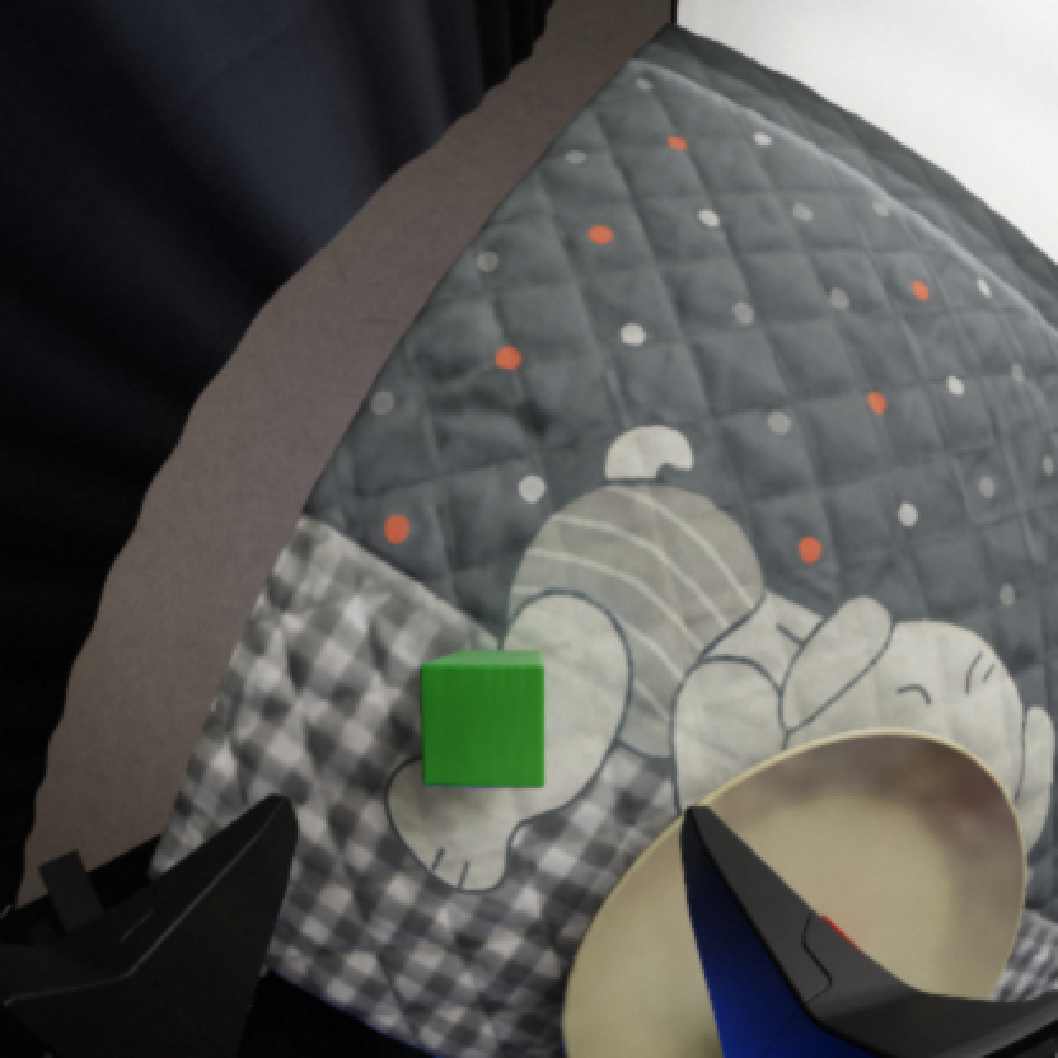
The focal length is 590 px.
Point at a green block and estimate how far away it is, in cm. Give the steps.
Position in the image: (489, 705)
Endpoints: (419, 719), (544, 719)
Size in the image = 544 − 419 = 125 px
Real size ≈ 2.8 cm
Depth = focal length × real size ÷ size in the image = 590 × 2.8 ÷ 125 = 13.2 cm
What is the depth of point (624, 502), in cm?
19.6
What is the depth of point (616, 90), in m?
0.210
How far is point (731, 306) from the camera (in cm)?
20.1
